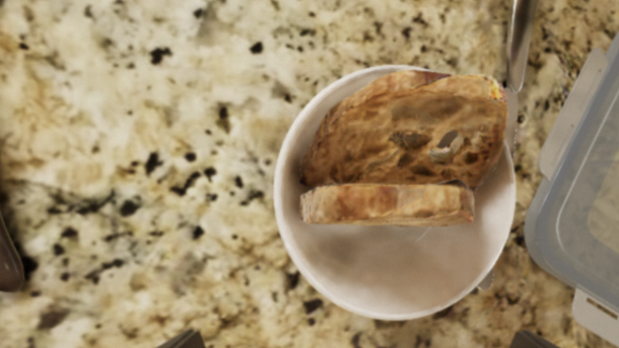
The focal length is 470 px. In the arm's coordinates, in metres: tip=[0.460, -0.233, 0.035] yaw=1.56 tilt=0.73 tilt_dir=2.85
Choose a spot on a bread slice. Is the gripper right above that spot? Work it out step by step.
Bread slice: at (353, 203)
Going straight down, the gripper lands at: (307, 275)
Offset right in the picture ≈ 0.010 m
Offset up in the picture ≈ 0.031 m
Picture right, in the arm's axes = (cos(yaw), sin(yaw)) = (cos(1.56), sin(1.56)) = (0.011, 1.000)
Picture up, in the arm's axes = (-sin(yaw), cos(yaw)) = (-1.000, 0.011)
Move = offset right * picture right + offset up * picture up = 0.010 * (0.011, 1.000) + 0.031 * (-1.000, 0.011) = (-0.031, 0.010) m
New position = tip + move = (0.460, -0.233) + (-0.031, 0.010) = (0.429, -0.223) m
Distance to move = sqrt((-0.031)^2 + 0.010^2) = 0.033 m
Lined up (within 0.02 m)? 0.033 >= 0.02, so no
